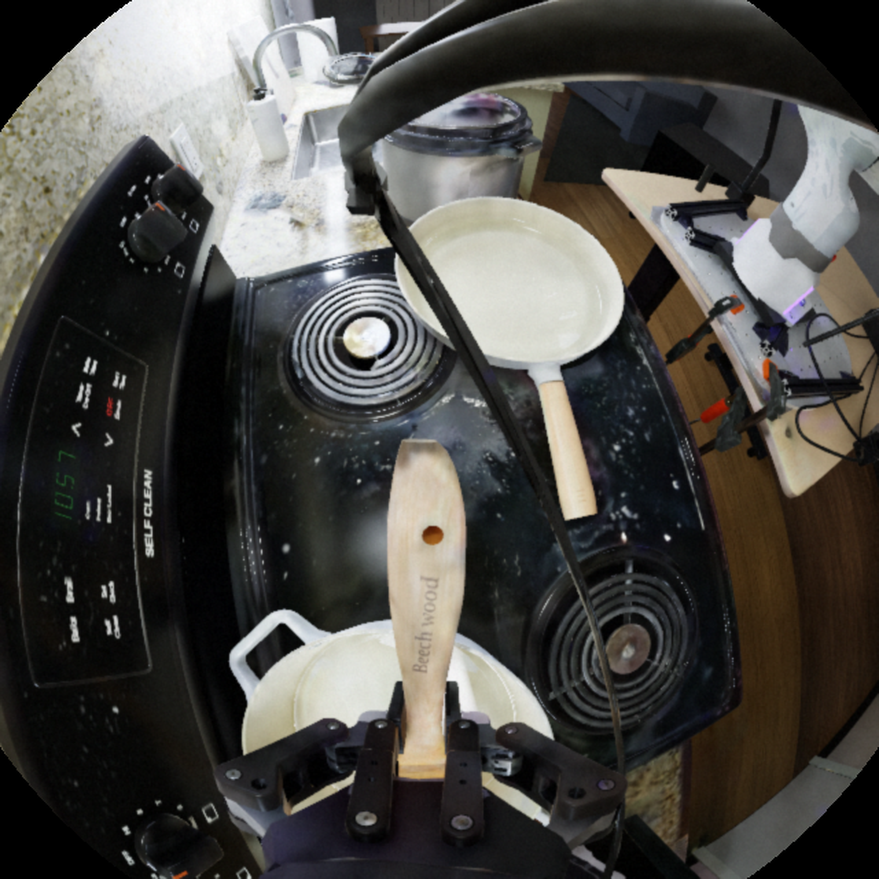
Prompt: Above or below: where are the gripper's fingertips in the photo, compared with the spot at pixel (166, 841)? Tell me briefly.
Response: In the photo, the gripper's fingertips are above the spot at pixel (166, 841).

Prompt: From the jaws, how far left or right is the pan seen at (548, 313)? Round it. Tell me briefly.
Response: Probably 0.14 m to the right.

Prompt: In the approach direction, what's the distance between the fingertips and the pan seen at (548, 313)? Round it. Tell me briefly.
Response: It's 0.22 m.

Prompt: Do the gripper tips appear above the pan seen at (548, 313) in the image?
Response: No.

